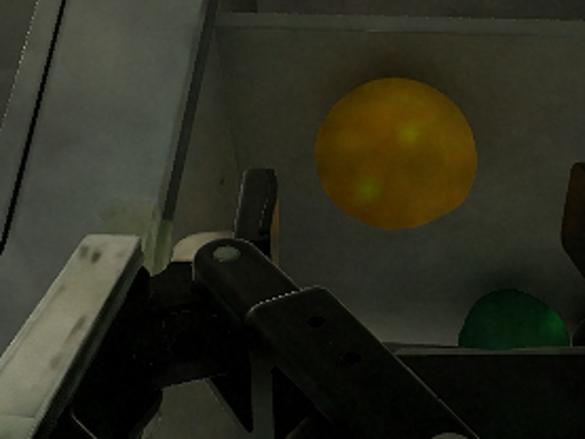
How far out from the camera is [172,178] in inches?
9.24

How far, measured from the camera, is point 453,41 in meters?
0.278

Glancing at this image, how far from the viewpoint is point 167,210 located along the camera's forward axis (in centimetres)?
22.7

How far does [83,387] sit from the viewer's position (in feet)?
0.313

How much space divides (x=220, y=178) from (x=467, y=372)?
8.74 inches

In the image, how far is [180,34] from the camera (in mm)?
260

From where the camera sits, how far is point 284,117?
32.0 cm

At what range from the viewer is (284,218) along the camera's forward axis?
0.386 meters

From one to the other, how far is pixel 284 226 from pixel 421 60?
0.139 metres

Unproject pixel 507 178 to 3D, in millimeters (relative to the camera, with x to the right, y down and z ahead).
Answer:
(104, -20, 346)

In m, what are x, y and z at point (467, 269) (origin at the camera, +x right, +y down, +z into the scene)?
(0.101, 0.028, 0.417)

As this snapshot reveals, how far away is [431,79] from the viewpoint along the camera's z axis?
11.61 inches
